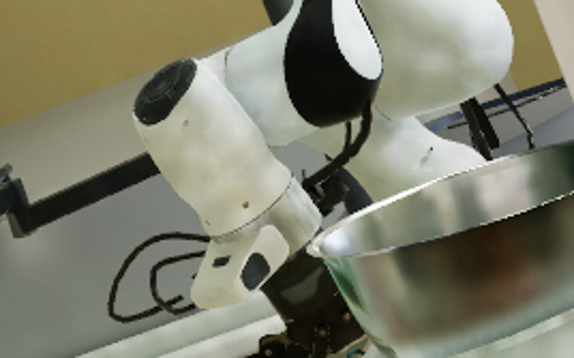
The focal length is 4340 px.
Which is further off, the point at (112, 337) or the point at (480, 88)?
The point at (112, 337)
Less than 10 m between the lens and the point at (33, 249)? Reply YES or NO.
YES
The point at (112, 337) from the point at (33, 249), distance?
Around 0.14 m
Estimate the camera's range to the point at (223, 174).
Around 3.62 m
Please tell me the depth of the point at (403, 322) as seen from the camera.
Around 2.82 m
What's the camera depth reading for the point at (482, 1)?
Around 3.98 m
